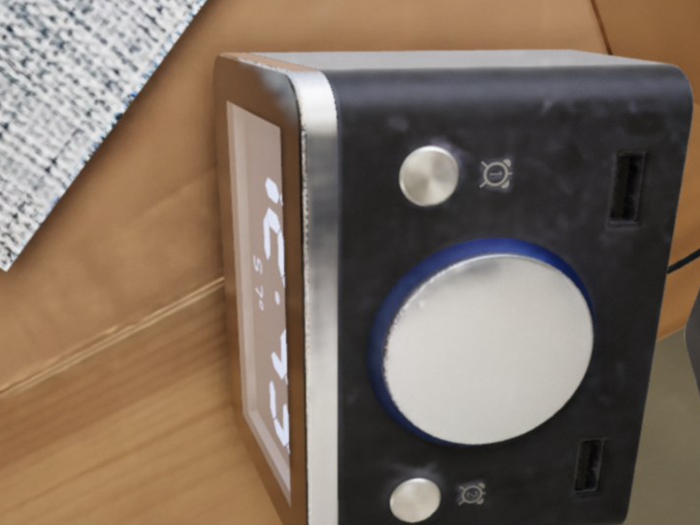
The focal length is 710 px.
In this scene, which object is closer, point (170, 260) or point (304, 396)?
point (304, 396)

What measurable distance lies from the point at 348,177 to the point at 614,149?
0.152 ft

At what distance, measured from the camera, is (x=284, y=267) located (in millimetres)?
130

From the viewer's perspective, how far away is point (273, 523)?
0.216 metres

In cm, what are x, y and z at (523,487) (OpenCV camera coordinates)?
(3.5, 4.5, 14.4)

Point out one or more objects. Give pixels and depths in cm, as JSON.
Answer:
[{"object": "black alarm clock", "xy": [397, 388], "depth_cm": 12.8}]

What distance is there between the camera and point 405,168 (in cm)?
11.7

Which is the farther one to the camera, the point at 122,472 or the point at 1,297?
the point at 122,472

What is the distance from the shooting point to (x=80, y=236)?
179 millimetres

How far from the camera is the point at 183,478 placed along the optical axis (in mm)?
206

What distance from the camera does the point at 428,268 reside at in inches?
4.85

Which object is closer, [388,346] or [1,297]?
[388,346]

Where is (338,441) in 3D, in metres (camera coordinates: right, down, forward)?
(-0.002, 0.033, 0.133)

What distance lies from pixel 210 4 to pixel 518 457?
0.397ft

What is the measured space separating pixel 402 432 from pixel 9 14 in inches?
4.86

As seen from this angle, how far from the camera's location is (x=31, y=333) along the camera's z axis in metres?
0.186

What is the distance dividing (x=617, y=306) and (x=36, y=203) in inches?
5.19

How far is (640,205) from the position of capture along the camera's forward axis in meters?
0.127
